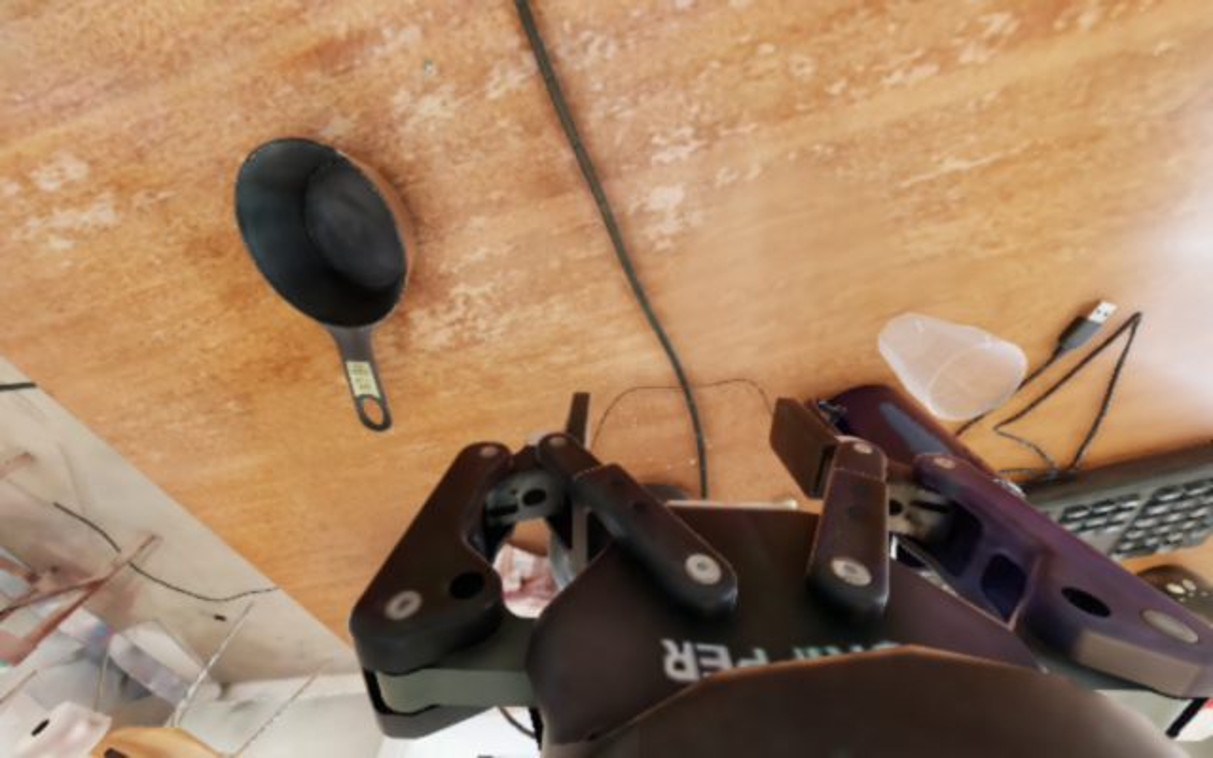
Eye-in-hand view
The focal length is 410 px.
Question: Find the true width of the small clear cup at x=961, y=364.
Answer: The true width of the small clear cup at x=961, y=364 is 5.0 centimetres.

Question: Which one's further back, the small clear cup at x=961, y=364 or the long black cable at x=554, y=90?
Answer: For the small clear cup at x=961, y=364 versus the long black cable at x=554, y=90, the deeper object is the small clear cup.

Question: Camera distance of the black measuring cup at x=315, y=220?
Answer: The black measuring cup at x=315, y=220 is at a depth of 23.6 centimetres.

